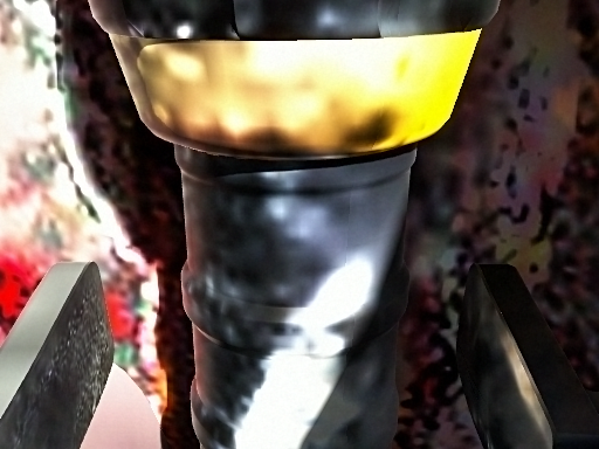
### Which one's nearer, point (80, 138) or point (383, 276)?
point (383, 276)

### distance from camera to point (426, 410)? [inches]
5.4

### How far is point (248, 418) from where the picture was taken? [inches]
4.2

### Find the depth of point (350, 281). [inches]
3.8

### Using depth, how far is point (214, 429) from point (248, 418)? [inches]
0.4

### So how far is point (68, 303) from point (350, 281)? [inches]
1.7

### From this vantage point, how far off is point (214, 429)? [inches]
4.4

